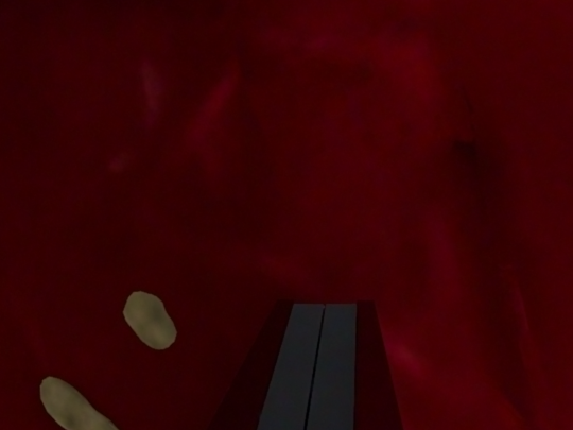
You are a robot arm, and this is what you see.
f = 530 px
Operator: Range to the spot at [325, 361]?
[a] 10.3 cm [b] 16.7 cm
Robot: a
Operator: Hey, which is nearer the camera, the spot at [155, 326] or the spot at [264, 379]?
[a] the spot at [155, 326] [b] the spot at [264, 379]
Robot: b
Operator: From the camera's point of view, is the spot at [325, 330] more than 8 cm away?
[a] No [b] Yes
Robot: b
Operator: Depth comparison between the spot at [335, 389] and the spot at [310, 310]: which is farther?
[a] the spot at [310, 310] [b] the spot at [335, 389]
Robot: a
